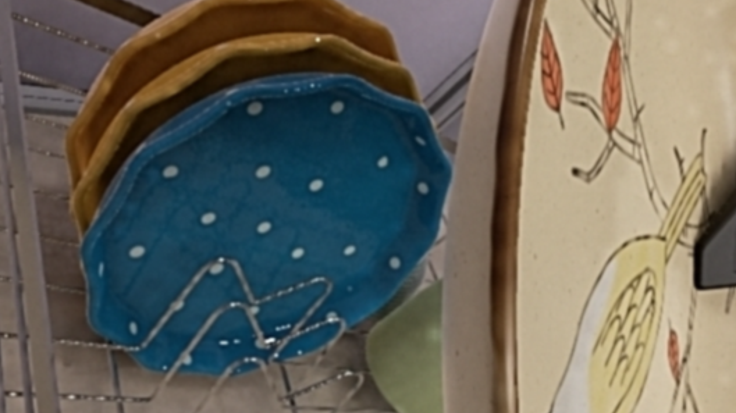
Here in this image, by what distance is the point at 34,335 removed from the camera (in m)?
0.317

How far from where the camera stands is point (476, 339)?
0.313ft

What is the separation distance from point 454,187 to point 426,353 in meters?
0.432

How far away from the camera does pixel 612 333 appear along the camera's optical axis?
0.175 meters

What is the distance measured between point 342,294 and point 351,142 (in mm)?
114

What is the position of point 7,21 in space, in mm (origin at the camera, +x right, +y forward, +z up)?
(-159, 401, 82)

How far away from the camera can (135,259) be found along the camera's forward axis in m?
0.433

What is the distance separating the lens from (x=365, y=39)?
1.582ft

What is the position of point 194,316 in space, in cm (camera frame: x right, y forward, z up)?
(-9.3, 47.8, -5.9)

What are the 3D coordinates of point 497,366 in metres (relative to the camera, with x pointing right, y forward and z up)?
(0.014, 0.091, -0.017)

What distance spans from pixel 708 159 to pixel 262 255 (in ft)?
0.942

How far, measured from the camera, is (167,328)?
1.556 ft

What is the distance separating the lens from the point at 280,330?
1.688 feet

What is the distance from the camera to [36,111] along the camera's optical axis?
2.034ft

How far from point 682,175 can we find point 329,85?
0.209 m

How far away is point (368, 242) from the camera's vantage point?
0.503 meters

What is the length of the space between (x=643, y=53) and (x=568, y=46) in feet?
0.144
